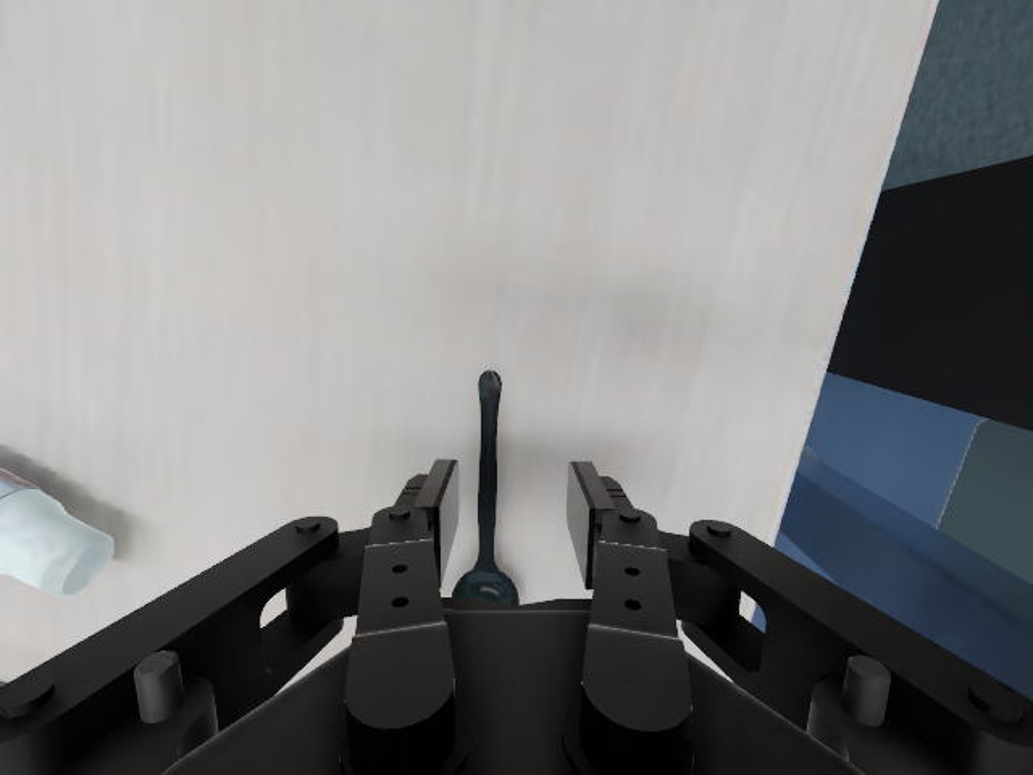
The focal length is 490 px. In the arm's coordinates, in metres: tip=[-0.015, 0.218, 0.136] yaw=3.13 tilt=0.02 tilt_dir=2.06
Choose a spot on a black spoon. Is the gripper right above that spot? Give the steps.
Black spoon: pixel (475, 586)
Where the gripper would land: (511, 442)
Offset right in the picture ~ -0.015 m
Offset up in the picture ~ -0.065 m
Picture right, in the arm's axes = (cos(yaw), sin(yaw)) = (cos(3.13), sin(3.13)) = (-1.000, 0.012)
Picture up, in the arm's axes = (-sin(yaw), cos(yaw)) = (-0.012, -1.000)
Move = offset right * picture right + offset up * picture up = -0.015 * (-1.000, 0.012) + (-0.065) * (-0.012, -1.000) = (0.016, 0.065) m
New position = tip + move = (-0.015, 0.218) + (0.016, 0.065) = (0.001, 0.283) m
Length of the move = sqrt(0.016**2 + 0.065**2) = 0.067 m
Lined up (within 0.02 m)? 0.067 >= 0.02, so no
